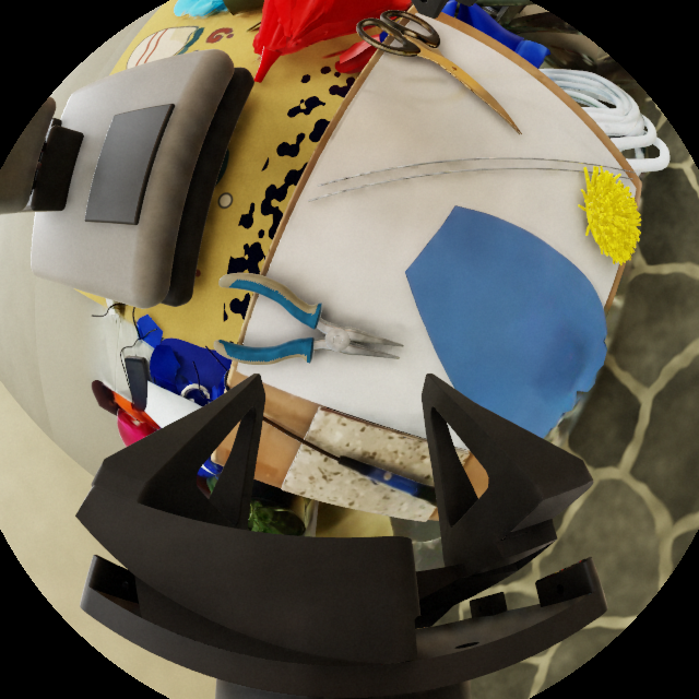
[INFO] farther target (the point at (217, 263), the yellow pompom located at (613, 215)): point at (217, 263)
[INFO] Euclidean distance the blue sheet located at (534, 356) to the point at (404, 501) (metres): 0.214
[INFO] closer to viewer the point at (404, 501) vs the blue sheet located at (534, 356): blue sheet located at (534, 356)
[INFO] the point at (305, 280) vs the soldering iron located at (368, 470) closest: point at (305, 280)
